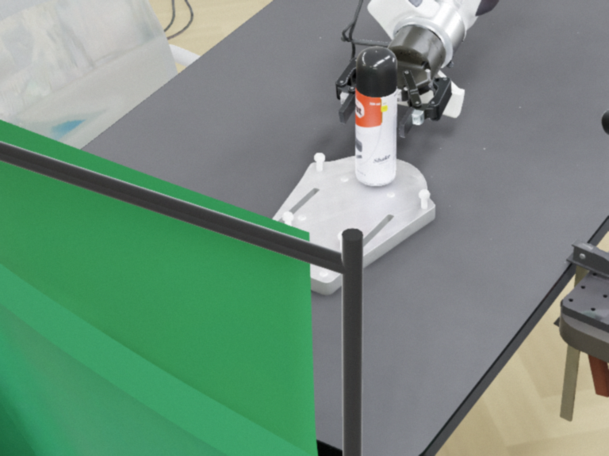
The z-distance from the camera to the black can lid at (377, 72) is 2.0 m.
